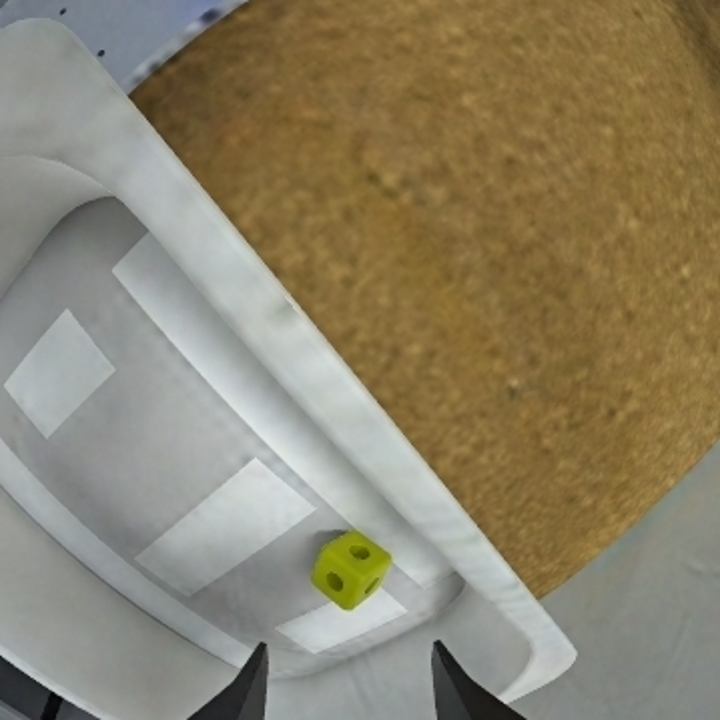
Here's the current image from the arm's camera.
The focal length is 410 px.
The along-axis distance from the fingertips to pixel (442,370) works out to 3 in.
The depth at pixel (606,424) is 10 in.
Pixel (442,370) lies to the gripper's right.
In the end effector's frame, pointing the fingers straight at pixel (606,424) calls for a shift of 7 in right and 3 in up.
